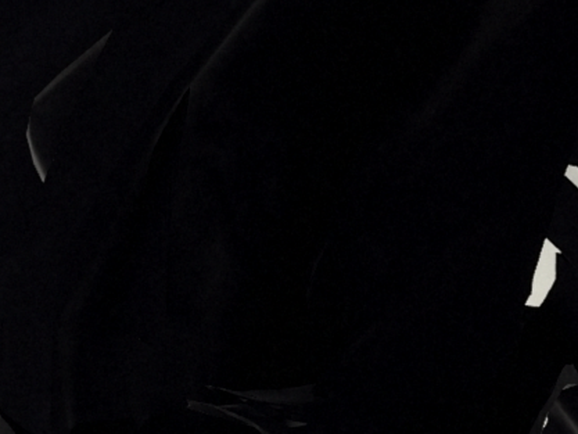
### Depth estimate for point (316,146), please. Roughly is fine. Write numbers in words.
sixteen centimetres

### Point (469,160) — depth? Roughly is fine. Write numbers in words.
twelve centimetres

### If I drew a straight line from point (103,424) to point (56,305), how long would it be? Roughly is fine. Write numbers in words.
six centimetres

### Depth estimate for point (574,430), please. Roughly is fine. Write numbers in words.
twenty-eight centimetres

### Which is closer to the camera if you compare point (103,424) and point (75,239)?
point (75,239)

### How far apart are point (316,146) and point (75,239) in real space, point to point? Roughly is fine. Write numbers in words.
five centimetres

